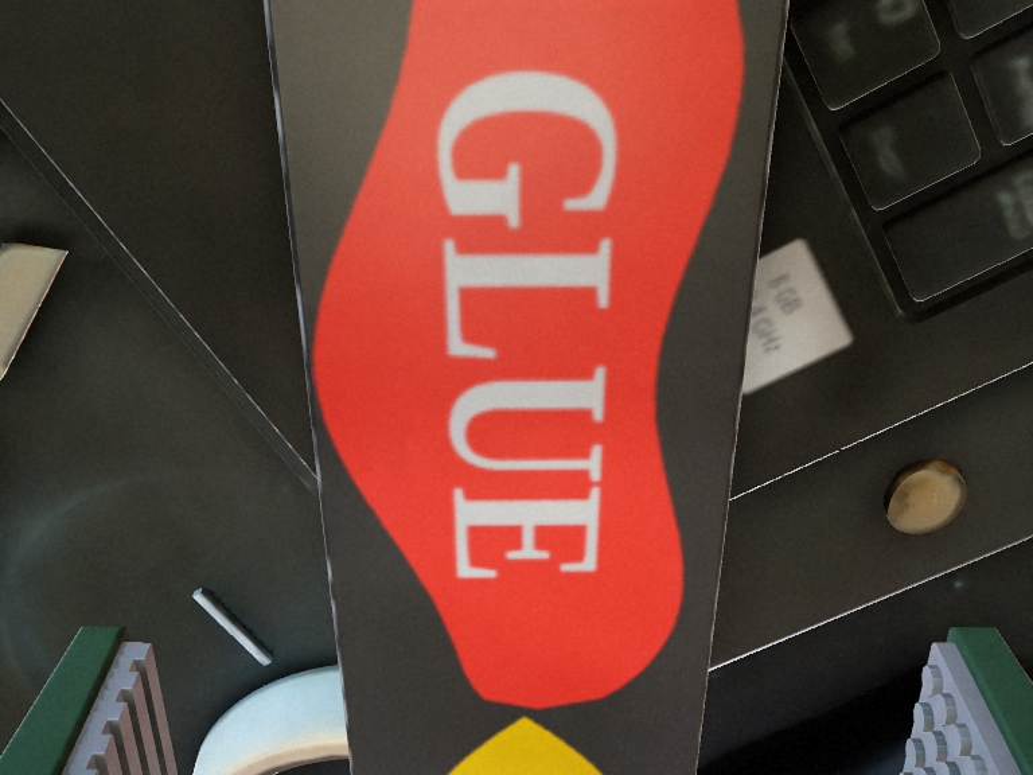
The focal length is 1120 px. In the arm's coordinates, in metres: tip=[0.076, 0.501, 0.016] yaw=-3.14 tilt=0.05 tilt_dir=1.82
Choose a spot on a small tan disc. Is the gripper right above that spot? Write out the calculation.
Small tan disc: pixel (935, 493)
Spot straight below the gripper: (532, 550)
Gap right in the picture ≈ 0.073 m
Gap up in the picture ≈ -0.023 m, ignoring height (the point only appears above the landing spot because of the viewpoint)
Picture right, in the arm's axes = (cos(yaw), sin(yaw)) = (cos(-3.14), sin(-3.14)) = (-1.000, -0.002)
Picture up, in the arm's axes = (-sin(yaw), cos(yaw)) = (0.002, -1.000)
Move = gap right · picture right + gap up · picture up = 0.073 · (-1.000, -0.002) + (-0.023) · (0.002, -1.000) = (-0.073, 0.023) m
New position = tip + move = (0.076, 0.501) + (-0.073, 0.023) = (0.003, 0.524) m
Length of the move = √((-0.073)² + 0.023²) = 0.077 m
Lined up (within 0.02 m)? 0.077 ≥ 0.02, so no
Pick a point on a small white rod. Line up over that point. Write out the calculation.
Small white rod: pixel (227, 624)
Spot straight below the gripper: (532, 550)
Gap right in the picture ≈ -0.063 m
Gap up in the picture ≈ -0.074 m
Picture right, in the arm's axes = (cos(yaw), sin(yaw)) = (cos(-3.14), sin(-3.14)) = (-1.000, -0.002)
Picture up, in the arm's axes = (-sin(yaw), cos(yaw)) = (0.002, -1.000)
Move = gap right · picture right + gap up · picture up = -0.063 · (-1.000, -0.002) + (-0.074) · (0.002, -1.000) = (0.063, 0.074) m
New position = tip + move = (0.076, 0.501) + (0.063, 0.074) = (0.139, 0.575) m
Length of the move = √(0.063² + 0.074²) = 0.097 m
Lined up before the move (within 0.02 m)? 0.097 ≥ 0.02, so no
